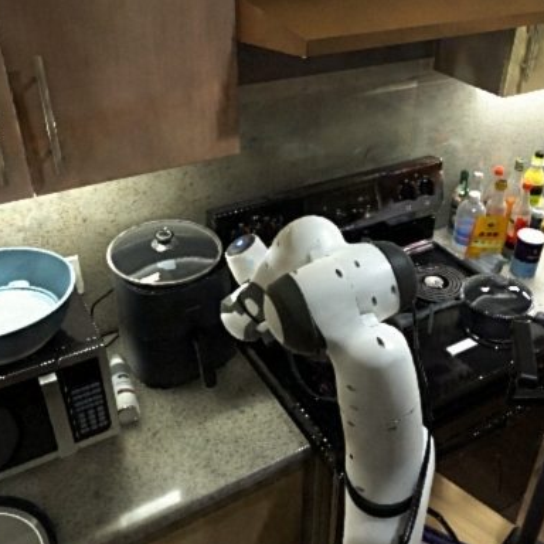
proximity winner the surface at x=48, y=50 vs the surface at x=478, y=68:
the surface at x=48, y=50
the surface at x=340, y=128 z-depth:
1.77 m
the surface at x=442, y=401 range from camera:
1.44 m
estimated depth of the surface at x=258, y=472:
1.37 m
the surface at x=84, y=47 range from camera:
1.06 m
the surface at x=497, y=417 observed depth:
1.59 m
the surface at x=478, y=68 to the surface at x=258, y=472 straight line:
1.18 m
